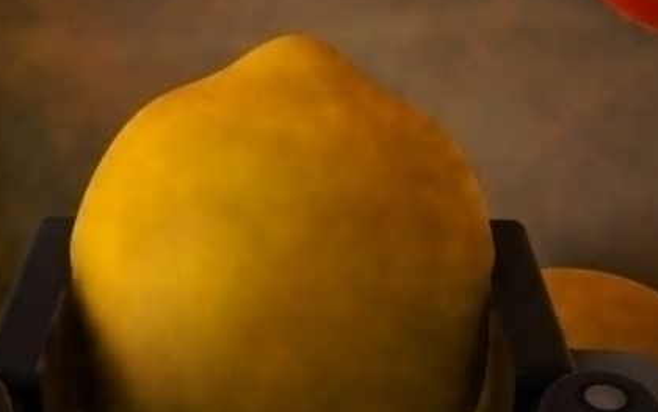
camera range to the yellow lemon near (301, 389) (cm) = 12.9
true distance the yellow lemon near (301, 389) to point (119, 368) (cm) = 2.1
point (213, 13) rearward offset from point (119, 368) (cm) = 8.9
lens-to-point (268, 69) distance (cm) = 14.2
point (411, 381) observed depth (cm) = 13.4
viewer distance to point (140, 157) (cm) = 13.8
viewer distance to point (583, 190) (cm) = 24.2
